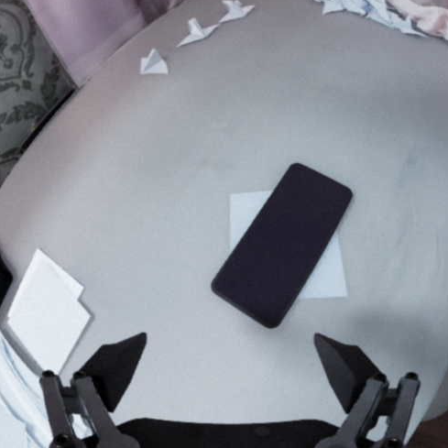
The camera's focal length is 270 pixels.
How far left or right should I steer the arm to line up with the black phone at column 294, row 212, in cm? right: 5.8 centimetres
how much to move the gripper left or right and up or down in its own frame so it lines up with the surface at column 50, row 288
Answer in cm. left: 21.2 centimetres / down: 1.3 centimetres
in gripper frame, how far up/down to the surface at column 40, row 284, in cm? down: 1.1 centimetres
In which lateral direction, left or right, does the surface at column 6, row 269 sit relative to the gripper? left
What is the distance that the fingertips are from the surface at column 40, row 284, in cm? 25.7 centimetres
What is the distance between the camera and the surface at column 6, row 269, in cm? 27.7 centimetres
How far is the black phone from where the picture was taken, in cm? 24.1 centimetres
